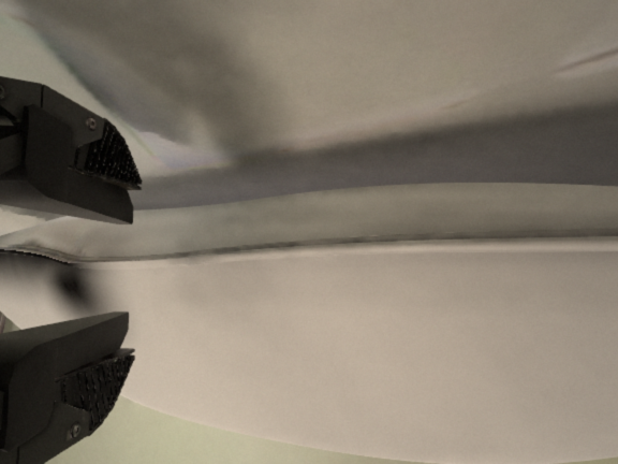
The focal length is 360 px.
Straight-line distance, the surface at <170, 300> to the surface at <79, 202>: 9.9cm.
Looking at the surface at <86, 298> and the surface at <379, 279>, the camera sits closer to the surface at <379, 279>.
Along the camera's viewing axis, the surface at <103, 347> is 14.8cm out.
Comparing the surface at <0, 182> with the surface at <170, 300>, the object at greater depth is the surface at <170, 300>.
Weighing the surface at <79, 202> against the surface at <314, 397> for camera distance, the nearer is the surface at <79, 202>.
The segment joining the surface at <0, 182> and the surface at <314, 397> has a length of 17.4cm.
